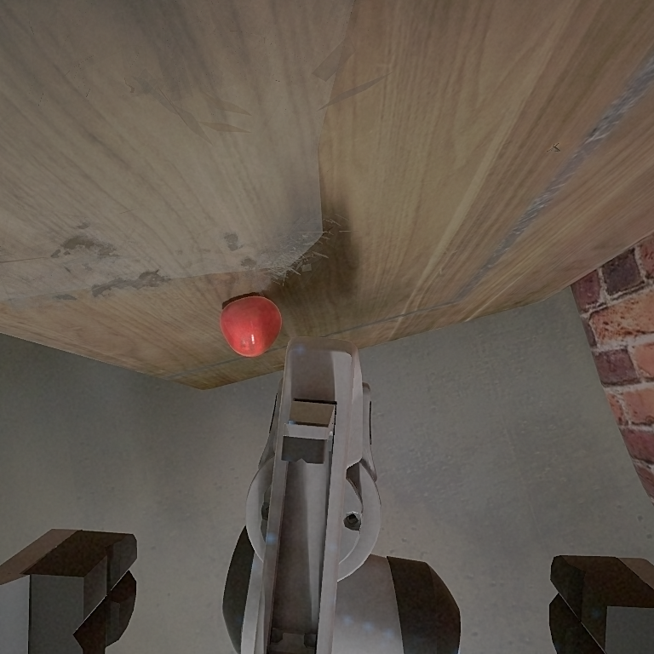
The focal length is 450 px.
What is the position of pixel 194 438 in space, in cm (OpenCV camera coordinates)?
(-26.8, 22.7, 92.0)

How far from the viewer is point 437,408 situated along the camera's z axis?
3.024 ft

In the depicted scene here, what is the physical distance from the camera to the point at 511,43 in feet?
0.68

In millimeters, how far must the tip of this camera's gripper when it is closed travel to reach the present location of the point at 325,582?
146

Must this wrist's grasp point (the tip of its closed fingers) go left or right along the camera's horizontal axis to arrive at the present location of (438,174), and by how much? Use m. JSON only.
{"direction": "right", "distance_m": 0.074}

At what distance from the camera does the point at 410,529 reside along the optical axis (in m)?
0.88

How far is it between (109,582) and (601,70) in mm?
307

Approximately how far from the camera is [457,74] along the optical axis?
0.22 m

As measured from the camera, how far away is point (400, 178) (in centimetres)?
30.0

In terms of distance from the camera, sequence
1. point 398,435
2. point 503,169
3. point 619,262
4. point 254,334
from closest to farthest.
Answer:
point 503,169 < point 254,334 < point 619,262 < point 398,435

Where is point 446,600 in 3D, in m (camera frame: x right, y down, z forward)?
(0.090, 0.207, 0.342)

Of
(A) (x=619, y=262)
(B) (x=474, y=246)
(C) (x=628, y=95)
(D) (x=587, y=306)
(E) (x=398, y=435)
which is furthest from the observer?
(E) (x=398, y=435)

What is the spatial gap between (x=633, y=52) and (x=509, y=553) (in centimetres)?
87.5

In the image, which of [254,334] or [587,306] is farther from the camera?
[587,306]

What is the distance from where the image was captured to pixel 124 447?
0.92 m

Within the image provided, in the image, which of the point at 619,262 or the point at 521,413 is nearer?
the point at 619,262

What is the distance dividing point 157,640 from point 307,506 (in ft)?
2.80

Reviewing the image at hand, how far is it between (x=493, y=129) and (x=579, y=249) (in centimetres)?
41.1

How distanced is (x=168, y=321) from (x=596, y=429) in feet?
2.81

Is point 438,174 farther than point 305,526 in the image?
Yes

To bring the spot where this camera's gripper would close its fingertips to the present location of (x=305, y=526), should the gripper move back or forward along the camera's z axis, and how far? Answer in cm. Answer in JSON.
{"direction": "forward", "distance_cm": 14.0}

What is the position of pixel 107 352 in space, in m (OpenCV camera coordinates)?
(-0.245, 0.029, 0.507)

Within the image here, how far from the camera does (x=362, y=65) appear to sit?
0.20 metres

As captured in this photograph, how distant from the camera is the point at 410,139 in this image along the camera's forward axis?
10.21 inches

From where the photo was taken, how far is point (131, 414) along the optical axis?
3.057 feet

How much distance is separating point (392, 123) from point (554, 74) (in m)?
0.09

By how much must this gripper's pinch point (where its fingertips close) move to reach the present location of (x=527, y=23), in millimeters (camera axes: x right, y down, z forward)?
(85, -179, 112)
